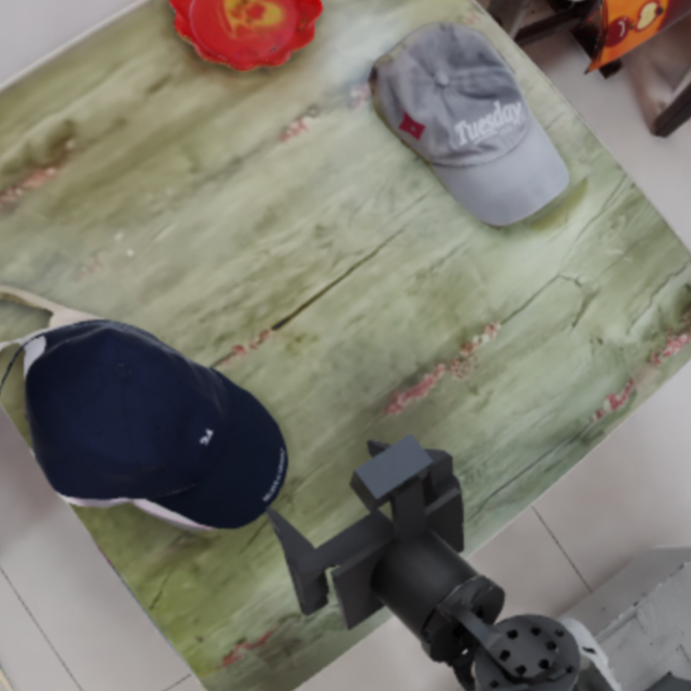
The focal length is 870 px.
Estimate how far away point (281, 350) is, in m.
0.984
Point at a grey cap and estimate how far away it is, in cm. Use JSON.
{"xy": [481, 132], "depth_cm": 100.6}
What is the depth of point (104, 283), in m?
1.003
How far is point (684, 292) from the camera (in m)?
1.004
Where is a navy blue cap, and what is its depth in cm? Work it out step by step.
Position in the image: (226, 455)
Opposite edges: (128, 498), (161, 341)
Apparent span = sqrt((161 - 128)^2 + (498 - 341)^2) = 160 px
Physical span ≈ 16.3 cm
Distance = focal length * physical span / apparent span = 870 * 16.3 / 160 = 88.6 cm
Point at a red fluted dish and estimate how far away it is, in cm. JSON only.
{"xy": [265, 24], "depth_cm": 108.9}
